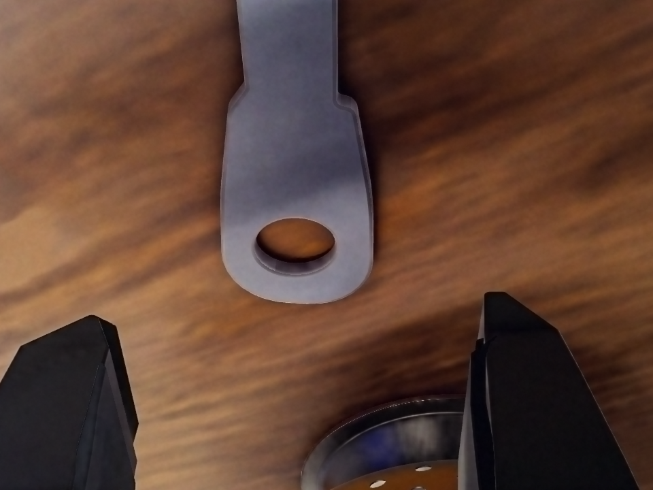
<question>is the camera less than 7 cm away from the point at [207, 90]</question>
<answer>No</answer>
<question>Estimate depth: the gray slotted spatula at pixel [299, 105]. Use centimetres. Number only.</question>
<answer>14.0</answer>
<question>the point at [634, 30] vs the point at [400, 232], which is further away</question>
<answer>point at [400, 232]</answer>
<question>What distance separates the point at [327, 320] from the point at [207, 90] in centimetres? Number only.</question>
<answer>5.1</answer>
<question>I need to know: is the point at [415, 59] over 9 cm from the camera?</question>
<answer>Yes</answer>
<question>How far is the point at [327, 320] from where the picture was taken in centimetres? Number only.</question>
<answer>17.7</answer>
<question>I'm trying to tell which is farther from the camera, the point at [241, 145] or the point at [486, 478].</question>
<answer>point at [241, 145]</answer>
